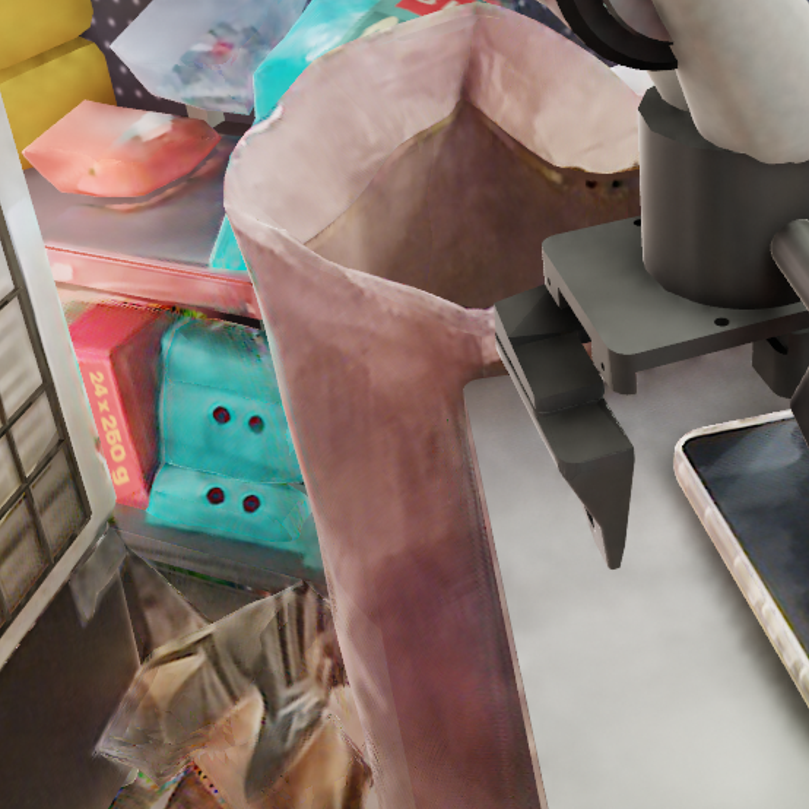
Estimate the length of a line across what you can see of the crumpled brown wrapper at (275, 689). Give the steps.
True size ≈ 21.5 cm
Edges: (224, 800), (320, 594)
Size in pixels = √((320 − 224)² + (800 − 594)²) = 227 px
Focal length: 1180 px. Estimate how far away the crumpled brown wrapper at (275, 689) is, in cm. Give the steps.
Depth = focal length × true size / size in pixels = 1180 × 21.5 / 227 = 111.8 cm
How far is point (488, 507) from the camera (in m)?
0.451
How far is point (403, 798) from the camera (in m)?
0.759
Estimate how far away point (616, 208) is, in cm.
88.5
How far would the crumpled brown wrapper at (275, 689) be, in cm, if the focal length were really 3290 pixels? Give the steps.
Depth = focal length × true size / size in pixels = 3290 × 21.5 / 227 = 311.6 cm
